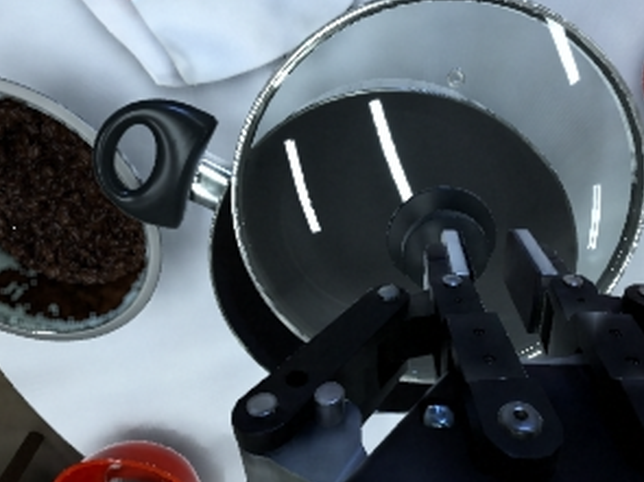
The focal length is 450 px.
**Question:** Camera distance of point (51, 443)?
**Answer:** 67.1 in or so.

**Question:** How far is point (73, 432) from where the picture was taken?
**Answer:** Maybe 21.9 in.

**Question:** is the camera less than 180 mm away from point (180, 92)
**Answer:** No

